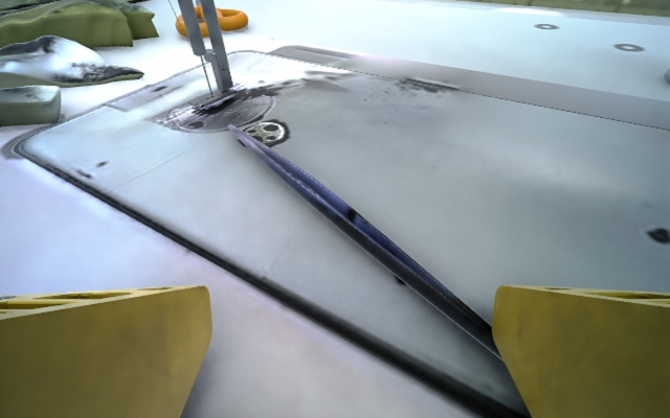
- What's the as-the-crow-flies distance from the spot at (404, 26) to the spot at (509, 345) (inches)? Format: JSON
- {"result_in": 13.1}
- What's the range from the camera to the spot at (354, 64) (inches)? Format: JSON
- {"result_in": 10.1}
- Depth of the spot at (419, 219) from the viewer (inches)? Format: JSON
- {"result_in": 5.0}
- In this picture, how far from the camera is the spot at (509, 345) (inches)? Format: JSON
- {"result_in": 3.0}
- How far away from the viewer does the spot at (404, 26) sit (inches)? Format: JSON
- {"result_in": 13.0}
